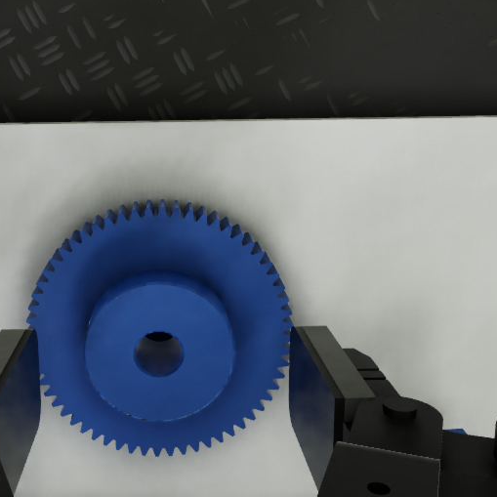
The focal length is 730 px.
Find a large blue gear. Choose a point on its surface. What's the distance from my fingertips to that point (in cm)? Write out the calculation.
Where the fingertips would meet: pixel (163, 376), depth: about 15.2 cm
Large blue gear: pixel (214, 353), depth: about 16.0 cm
Forward = object depth - fingertip depth = 16.0 - 15.2 = 0.8 cm
Right of the fingertips: about 1.1 cm
Down from the fingertips: about -0.3 cm
Distance = sqrt(forward^2 + right^2 + down^2) = sqrt(0.8^2 + 1.1^2 + (-0.3)^2) = 1.4 cm
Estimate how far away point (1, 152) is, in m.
0.172
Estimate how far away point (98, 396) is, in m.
0.174
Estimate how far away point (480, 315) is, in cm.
17.8
